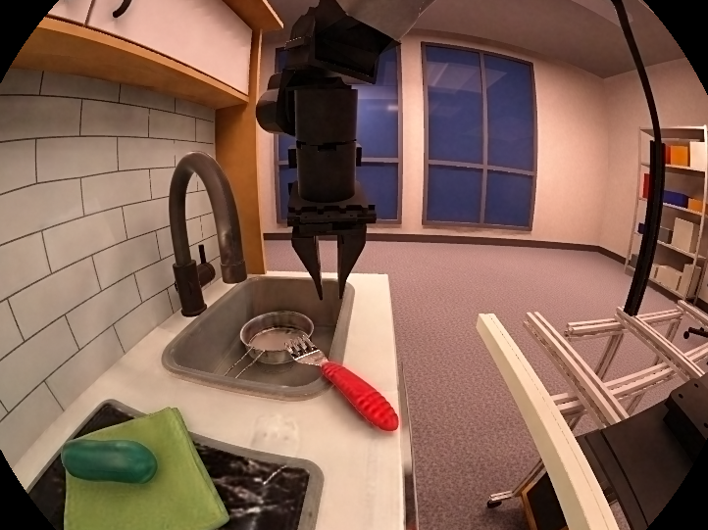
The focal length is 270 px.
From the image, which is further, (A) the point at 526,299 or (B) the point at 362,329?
(A) the point at 526,299

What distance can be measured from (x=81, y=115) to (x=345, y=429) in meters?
0.344

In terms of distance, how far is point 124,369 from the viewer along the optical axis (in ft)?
0.607

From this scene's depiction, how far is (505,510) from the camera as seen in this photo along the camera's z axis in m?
0.453

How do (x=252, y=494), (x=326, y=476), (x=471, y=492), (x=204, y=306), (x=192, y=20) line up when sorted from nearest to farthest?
(x=252, y=494) < (x=326, y=476) < (x=192, y=20) < (x=204, y=306) < (x=471, y=492)

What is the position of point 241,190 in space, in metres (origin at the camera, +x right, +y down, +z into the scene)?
(-0.177, -0.118, 0.396)

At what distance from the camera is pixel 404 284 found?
2.039 meters

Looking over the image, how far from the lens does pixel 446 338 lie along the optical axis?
1340 mm

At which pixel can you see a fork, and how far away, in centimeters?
[345, 382], 18.4 centimeters

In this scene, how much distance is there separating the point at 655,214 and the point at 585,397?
0.277 m

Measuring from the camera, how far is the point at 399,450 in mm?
142

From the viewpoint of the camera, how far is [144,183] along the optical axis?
23.6cm

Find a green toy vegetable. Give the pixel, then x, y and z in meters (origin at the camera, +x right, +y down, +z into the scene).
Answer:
(126, 461), at (-0.116, 0.101, 0.078)

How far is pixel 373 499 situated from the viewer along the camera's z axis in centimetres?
11.0

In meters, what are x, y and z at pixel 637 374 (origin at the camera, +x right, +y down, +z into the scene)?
(0.325, 0.124, 0.170)

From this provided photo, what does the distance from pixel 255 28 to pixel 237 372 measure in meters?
0.516

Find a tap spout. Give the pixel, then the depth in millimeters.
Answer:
(218, 197), 195 millimeters

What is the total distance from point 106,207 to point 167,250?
11.0 centimetres

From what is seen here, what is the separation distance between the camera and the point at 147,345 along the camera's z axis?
0.229 m

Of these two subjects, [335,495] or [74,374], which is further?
[74,374]
